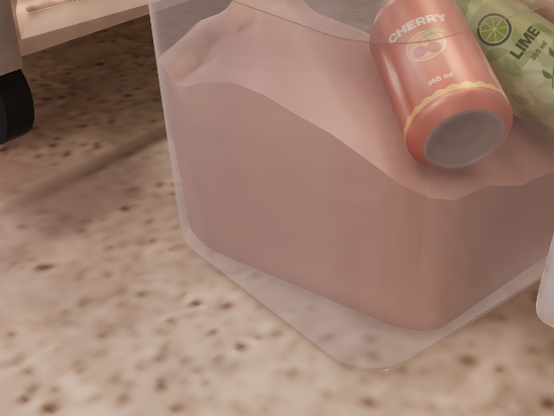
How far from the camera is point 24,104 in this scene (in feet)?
2.533

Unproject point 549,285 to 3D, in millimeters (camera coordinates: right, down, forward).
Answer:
(166, 47, 471)

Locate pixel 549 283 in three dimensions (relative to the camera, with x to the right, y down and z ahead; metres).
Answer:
(0.166, 0.046, 0.471)

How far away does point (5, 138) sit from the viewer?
2.563ft

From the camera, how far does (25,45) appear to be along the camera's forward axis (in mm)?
631

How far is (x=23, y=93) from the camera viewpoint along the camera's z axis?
76.9 cm

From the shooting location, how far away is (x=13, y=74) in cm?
76.3

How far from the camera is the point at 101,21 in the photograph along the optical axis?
0.684 m

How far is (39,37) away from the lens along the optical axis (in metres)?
0.639

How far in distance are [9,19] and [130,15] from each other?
5.19 inches

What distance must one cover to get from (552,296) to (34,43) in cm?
44.3

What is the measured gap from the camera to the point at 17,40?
0.615 metres

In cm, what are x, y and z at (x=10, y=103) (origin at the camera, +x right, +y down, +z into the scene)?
(-25.9, -10.1, 76.0)

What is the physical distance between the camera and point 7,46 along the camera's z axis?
0.609 meters
